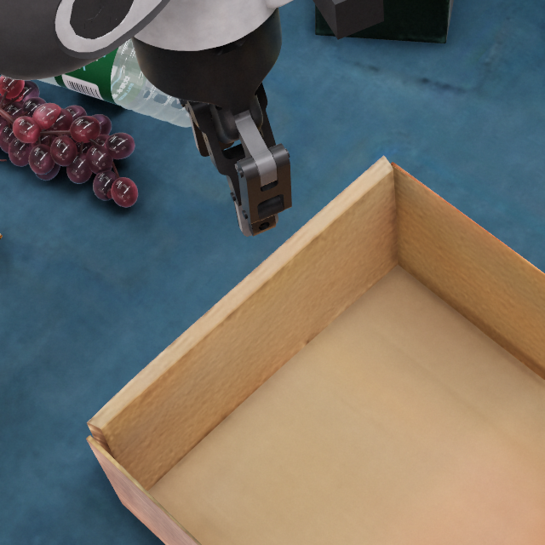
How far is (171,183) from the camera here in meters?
1.063

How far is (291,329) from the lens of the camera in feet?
3.116

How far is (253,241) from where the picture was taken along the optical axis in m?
1.029

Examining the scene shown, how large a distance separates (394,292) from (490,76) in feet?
0.661

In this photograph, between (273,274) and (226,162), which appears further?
(273,274)

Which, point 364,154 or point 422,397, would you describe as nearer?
point 422,397

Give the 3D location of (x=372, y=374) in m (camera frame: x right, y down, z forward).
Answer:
(0.066, 0.067, 0.961)

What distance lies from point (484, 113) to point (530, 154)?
4.9 centimetres

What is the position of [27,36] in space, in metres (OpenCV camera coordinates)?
(-0.094, -0.091, 0.561)

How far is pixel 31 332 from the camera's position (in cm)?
100.7

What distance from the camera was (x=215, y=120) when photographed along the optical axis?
29.59 inches

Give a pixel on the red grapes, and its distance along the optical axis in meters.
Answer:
[64,137], 1.050 meters

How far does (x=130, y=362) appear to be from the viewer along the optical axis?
3.238 feet

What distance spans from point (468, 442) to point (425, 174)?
0.213 metres

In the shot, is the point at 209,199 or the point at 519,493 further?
the point at 209,199

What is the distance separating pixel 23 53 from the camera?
0.568 m

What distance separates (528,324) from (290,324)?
0.151 meters

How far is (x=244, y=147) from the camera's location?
0.742 metres
